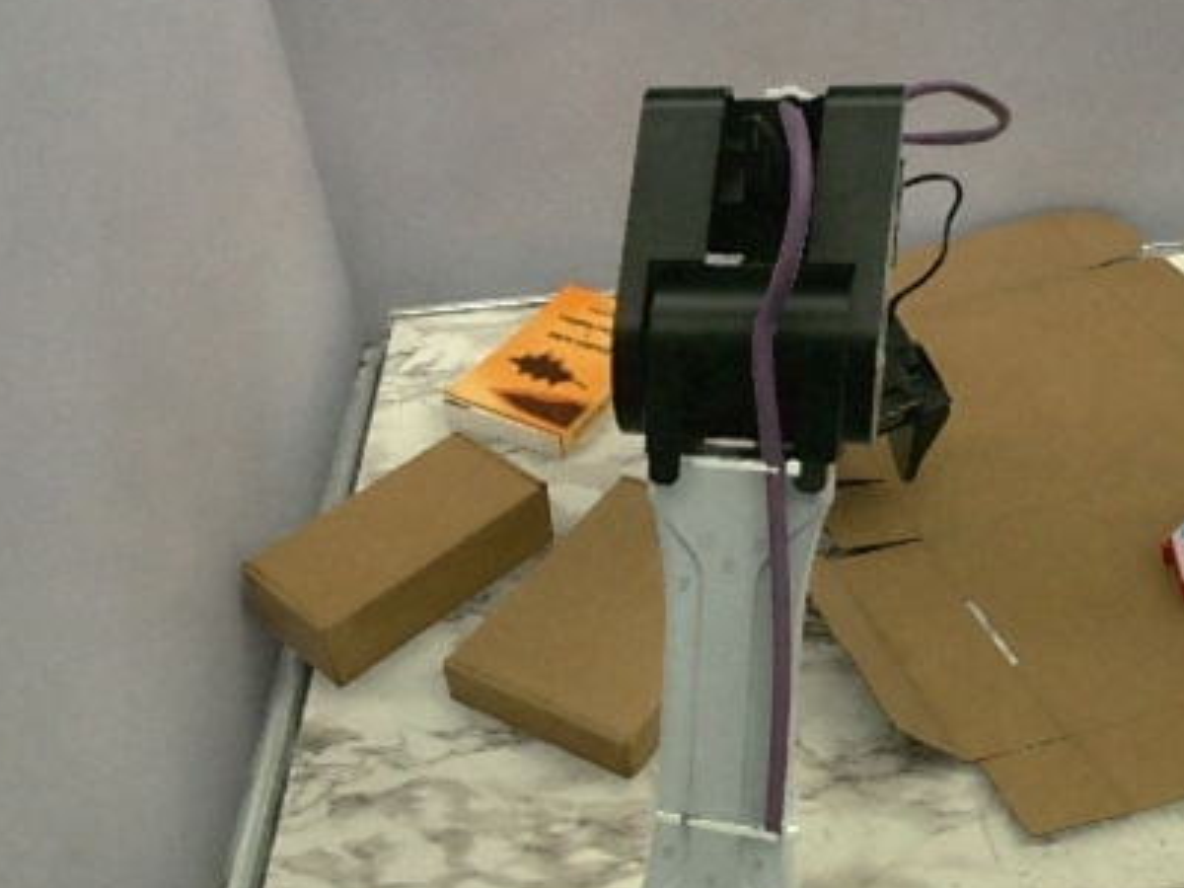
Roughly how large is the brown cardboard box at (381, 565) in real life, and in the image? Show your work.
True size ≈ 19.7 cm
Edge pixels: (277, 636), (525, 470)
Apparent size = √((525 - 277)² + (636 - 470)²) = 298 px
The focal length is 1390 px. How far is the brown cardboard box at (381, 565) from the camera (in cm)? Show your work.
Distance = focal length · true size / apparent size = 1390 · 19.7 / 298 = 91.9 cm
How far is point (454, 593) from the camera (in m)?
0.911
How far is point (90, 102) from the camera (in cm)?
74.3
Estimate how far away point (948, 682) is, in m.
0.813
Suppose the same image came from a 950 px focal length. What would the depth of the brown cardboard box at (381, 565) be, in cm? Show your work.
Distance = focal length · true size / apparent size = 950 · 19.7 / 298 = 62.8 cm
